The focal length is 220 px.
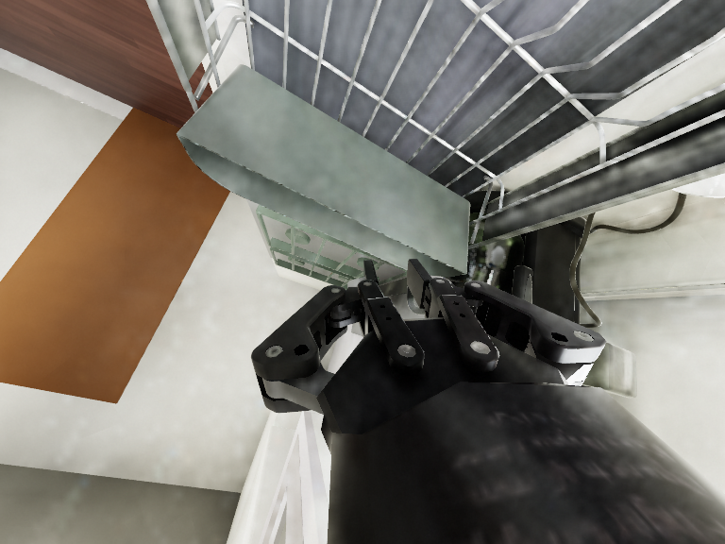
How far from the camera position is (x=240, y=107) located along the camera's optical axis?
0.654 ft

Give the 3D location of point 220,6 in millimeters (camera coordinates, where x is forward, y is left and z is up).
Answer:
(167, 107, 201)

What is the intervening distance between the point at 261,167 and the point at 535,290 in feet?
1.13

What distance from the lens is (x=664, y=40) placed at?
0.14m

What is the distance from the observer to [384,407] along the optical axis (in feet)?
0.21

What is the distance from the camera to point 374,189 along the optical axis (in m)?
0.24

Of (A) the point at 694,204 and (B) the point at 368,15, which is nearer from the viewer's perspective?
(B) the point at 368,15

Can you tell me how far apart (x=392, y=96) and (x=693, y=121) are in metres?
0.22

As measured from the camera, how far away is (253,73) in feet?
0.69

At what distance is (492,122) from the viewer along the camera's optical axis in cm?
22.2

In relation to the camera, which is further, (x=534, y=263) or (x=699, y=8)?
(x=534, y=263)

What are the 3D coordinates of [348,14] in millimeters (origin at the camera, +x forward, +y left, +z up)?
(178, 11, 207)

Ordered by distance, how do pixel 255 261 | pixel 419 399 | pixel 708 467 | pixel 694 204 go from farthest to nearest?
pixel 255 261
pixel 694 204
pixel 708 467
pixel 419 399

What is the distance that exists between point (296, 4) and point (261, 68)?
7.5 centimetres

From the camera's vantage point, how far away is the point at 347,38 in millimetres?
193

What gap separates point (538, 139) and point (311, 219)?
252 mm

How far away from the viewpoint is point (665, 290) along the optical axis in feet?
0.92
